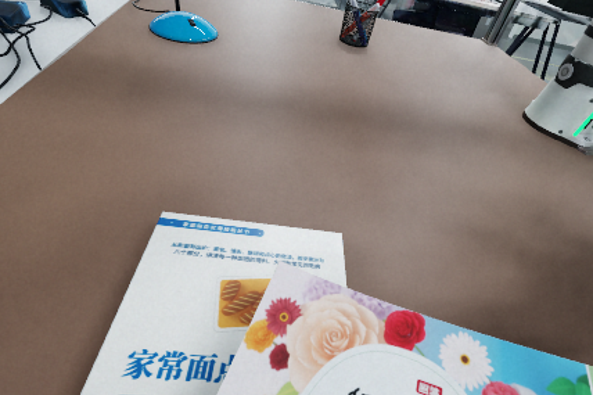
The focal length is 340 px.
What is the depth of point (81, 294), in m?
0.29
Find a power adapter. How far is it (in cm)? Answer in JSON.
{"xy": [0, 9], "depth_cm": 61.2}
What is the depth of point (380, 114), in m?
0.66
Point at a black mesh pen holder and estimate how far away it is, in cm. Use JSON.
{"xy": [359, 42], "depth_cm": 96.8}
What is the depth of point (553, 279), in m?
0.42
